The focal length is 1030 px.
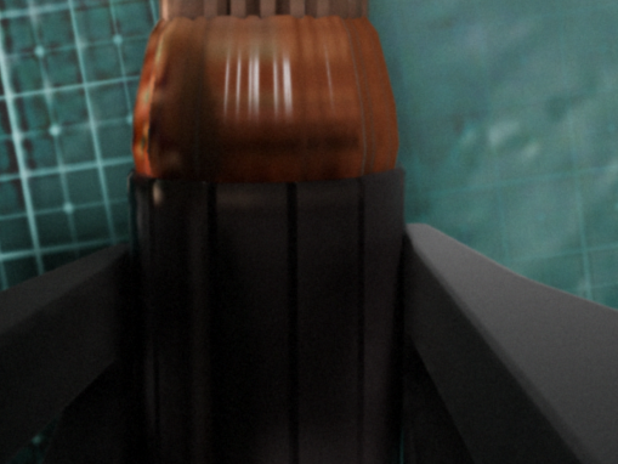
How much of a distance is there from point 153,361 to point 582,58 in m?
0.064

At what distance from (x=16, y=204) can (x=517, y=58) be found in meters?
0.066

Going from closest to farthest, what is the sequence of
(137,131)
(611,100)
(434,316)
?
(434,316), (137,131), (611,100)

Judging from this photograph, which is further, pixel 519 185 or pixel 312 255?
pixel 519 185

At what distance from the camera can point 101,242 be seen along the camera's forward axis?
133mm

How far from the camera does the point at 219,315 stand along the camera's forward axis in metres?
0.099

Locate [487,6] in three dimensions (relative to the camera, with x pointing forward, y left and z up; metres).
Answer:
(0.126, -0.022, 0.028)

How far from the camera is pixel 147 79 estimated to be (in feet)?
0.343

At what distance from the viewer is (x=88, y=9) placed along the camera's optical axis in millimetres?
128

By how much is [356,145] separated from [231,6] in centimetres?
1.8

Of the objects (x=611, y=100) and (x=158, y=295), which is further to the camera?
(x=611, y=100)

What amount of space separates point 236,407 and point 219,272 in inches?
0.52

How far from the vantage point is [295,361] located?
9.9 cm

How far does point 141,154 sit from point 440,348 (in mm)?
40

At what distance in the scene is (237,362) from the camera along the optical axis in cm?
9.9

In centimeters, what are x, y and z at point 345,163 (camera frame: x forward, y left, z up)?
(9.9, -0.3, 0.7)

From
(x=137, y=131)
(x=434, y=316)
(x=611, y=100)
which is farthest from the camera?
(x=611, y=100)

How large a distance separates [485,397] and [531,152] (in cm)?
7.1

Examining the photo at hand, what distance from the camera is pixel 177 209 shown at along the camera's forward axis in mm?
99

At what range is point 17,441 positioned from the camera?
0.077m

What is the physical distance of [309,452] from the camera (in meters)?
0.101

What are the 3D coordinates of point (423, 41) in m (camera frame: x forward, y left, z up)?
(0.127, -0.014, 0.023)
